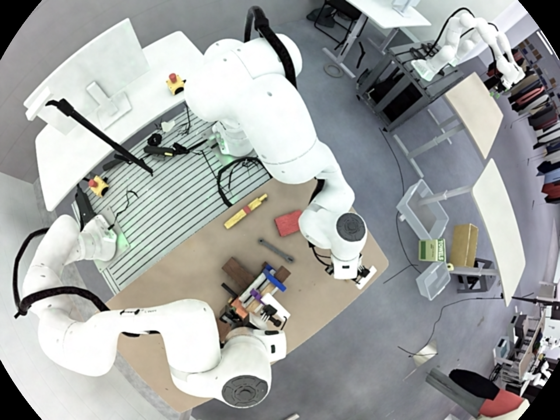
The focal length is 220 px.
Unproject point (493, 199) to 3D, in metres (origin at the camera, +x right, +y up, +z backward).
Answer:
(1.600, 0.080, -1.083)

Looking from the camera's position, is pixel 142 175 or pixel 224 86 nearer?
pixel 224 86

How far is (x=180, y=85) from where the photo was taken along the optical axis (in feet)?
2.794

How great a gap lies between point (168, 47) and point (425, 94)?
1.872 meters

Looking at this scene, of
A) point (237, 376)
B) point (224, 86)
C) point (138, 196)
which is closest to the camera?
point (237, 376)

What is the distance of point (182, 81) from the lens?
0.850 metres

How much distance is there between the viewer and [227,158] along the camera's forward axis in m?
0.953

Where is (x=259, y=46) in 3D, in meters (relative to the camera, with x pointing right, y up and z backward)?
(-0.034, 0.265, -0.285)

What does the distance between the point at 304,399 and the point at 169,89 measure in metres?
2.603

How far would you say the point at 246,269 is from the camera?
0.777 m

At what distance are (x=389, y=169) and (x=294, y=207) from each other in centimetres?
159.4

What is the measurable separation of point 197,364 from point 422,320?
8.129ft

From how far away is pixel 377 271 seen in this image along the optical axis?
852mm

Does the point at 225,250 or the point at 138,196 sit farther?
the point at 138,196

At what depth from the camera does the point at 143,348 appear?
65.6cm

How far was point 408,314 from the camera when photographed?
1792 millimetres

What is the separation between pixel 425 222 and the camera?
73.40 inches

